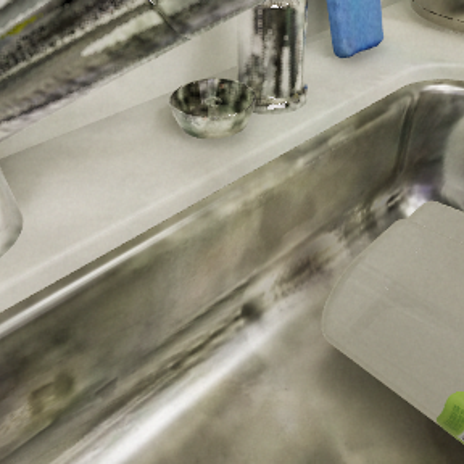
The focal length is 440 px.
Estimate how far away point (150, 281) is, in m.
0.242
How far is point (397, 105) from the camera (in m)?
0.343
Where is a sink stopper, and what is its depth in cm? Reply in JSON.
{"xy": [194, 113], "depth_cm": 29.0}
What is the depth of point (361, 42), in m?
0.354
